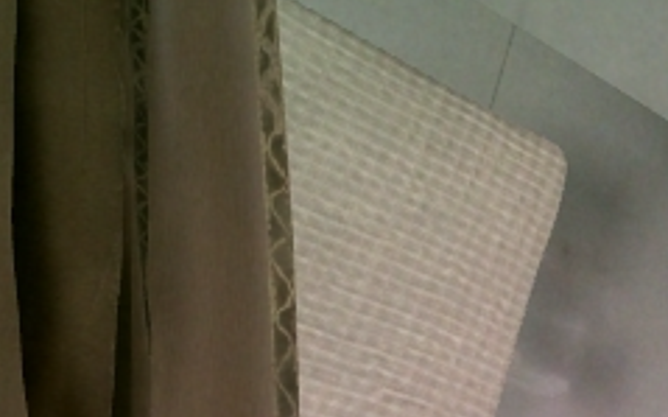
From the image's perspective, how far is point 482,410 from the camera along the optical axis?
52.2 centimetres

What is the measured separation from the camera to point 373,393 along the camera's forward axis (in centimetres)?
49.3

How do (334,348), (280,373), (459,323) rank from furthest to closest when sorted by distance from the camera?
(459,323)
(334,348)
(280,373)

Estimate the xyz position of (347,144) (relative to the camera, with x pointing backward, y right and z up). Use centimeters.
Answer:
(-49.5, 0.8, 3.3)

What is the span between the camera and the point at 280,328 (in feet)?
0.413

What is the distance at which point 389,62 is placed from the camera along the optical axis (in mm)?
509

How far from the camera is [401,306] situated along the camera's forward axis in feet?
1.650

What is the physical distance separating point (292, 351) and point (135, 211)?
0.163m

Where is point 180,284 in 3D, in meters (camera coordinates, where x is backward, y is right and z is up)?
(-0.246, -0.038, -0.020)

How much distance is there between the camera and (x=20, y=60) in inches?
10.98

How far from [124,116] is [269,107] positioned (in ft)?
0.563

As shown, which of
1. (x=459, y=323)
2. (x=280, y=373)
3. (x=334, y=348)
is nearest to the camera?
(x=280, y=373)

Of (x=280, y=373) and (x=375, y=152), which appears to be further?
(x=375, y=152)

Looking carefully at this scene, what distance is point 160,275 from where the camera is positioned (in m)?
0.266

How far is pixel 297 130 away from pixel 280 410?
36.3cm

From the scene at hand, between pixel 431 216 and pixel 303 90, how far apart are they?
9.8cm

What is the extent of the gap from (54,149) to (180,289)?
6.6 cm

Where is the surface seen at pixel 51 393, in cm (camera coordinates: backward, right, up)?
(-28.6, -8.2, -5.5)

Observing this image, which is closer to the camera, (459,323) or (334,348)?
(334,348)

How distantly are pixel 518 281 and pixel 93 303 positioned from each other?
1.004 feet

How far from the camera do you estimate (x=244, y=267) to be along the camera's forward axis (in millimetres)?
165

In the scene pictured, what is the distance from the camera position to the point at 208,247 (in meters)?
0.202

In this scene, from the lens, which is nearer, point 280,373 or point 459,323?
point 280,373
